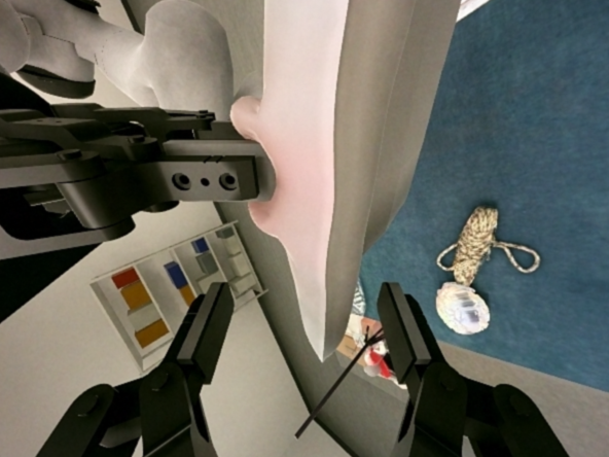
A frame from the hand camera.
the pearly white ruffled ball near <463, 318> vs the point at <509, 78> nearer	the point at <509, 78>
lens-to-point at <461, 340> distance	58 centimetres
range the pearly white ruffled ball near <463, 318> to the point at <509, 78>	44 centimetres
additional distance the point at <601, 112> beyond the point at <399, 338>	20 centimetres
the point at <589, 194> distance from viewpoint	33 centimetres
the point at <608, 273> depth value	34 centimetres
